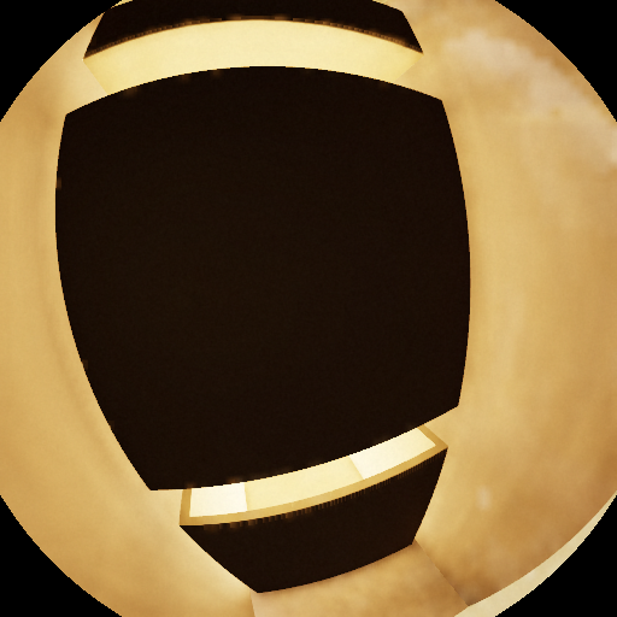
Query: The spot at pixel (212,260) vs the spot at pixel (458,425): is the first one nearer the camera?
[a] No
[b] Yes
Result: [b]
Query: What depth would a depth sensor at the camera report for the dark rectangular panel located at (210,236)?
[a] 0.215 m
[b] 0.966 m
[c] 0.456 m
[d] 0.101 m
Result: [d]
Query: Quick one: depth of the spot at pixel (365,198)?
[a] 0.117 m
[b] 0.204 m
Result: [a]
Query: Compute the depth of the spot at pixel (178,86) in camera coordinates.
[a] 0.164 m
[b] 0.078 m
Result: [b]
